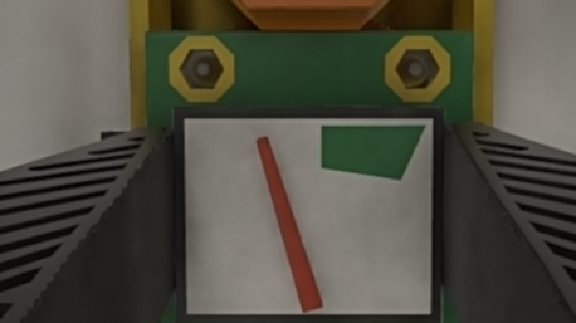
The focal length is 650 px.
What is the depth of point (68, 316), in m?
0.06
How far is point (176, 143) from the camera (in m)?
0.10
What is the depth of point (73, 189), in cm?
8.2
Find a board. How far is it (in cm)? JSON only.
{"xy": [259, 248], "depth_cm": 10.6}
